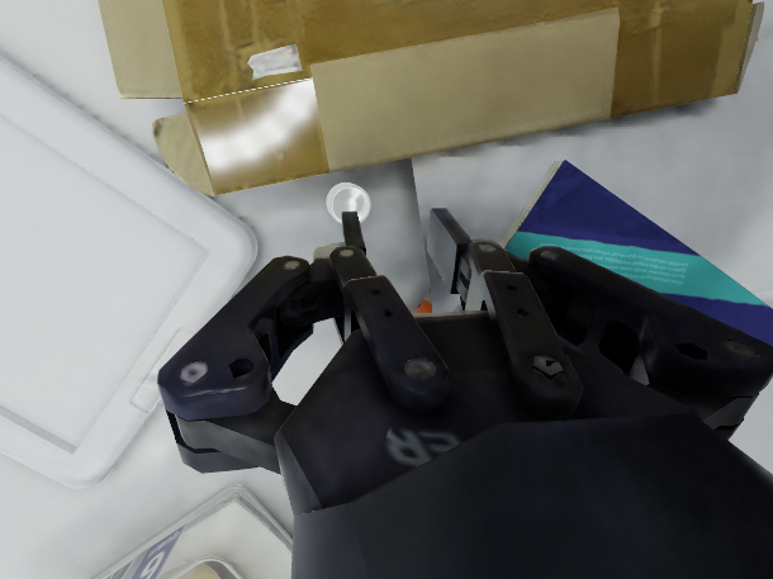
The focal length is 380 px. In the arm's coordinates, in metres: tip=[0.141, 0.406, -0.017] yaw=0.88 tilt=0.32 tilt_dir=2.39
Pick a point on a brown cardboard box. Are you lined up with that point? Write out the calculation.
Brown cardboard box: pixel (297, 46)
Going straight down, the gripper lands at: (371, 214)
Error right in the picture ≈ -0.040 m
Error up in the picture ≈ 0.080 m
Picture right, in the arm's axes = (cos(yaw), sin(yaw)) = (cos(0.88), sin(0.88)) = (0.637, 0.771)
Picture up, in the arm's axes = (-sin(yaw), cos(yaw)) = (-0.771, 0.637)
Move = error right × picture right + error up × picture up = -0.040 × (0.637, 0.771) + 0.080 × (-0.771, 0.637) = (-0.087, 0.020) m
Target = tip + move = (0.141, 0.406) + (-0.087, 0.020) = (0.054, 0.426) m
Distance to move = √((-0.087)² + 0.020²) = 0.089 m
Lined up (within 0.02 m)? 0.089 ≥ 0.02, so no
